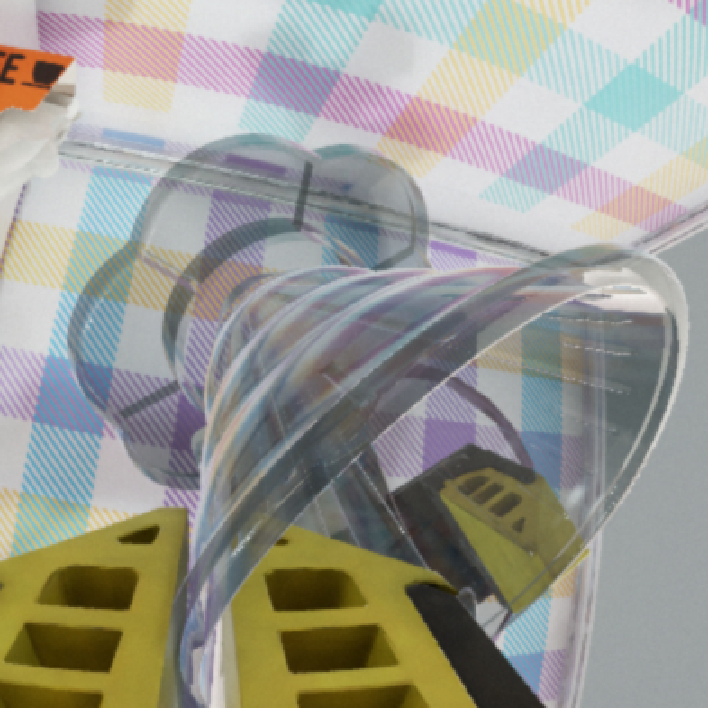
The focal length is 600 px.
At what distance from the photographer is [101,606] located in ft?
0.222

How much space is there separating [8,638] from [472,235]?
0.928m

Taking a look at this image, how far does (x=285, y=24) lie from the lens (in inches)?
20.72

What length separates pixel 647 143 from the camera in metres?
0.654

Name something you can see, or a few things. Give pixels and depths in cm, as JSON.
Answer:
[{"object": "grey dripper", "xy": [227, 303], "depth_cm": 12.3}]

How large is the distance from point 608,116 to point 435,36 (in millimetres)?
234

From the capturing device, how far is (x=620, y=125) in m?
0.628

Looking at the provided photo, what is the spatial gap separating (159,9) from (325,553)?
59.1 cm

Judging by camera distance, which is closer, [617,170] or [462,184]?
[617,170]

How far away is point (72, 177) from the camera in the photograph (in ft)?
2.384

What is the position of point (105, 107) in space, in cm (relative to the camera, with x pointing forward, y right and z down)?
(65.3, -30.4, -30.9)

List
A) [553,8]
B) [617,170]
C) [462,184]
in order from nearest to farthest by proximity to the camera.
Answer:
[553,8]
[617,170]
[462,184]

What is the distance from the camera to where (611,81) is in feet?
1.844

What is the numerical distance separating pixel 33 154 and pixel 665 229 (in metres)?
0.879

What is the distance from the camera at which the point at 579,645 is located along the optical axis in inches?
33.07

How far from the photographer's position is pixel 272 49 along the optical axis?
56.3 centimetres

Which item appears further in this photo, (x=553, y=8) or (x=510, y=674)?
(x=553, y=8)

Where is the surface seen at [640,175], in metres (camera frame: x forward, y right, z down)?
(0.722, 0.395, -0.226)
